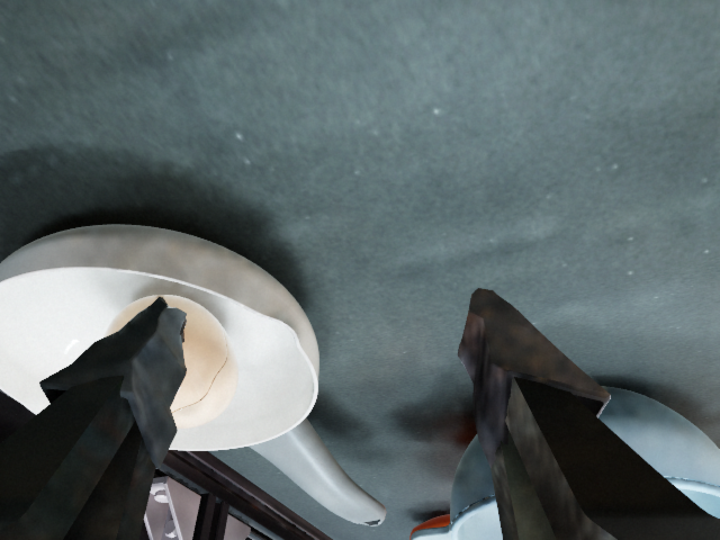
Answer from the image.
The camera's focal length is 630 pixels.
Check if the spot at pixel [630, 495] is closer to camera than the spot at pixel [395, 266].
Yes.
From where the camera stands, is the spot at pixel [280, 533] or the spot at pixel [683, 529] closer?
The spot at pixel [683, 529].
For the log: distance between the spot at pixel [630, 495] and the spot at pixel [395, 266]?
0.144 meters.
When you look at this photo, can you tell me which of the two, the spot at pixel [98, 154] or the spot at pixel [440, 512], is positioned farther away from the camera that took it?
The spot at pixel [440, 512].
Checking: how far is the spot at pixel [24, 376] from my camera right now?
0.237 meters.
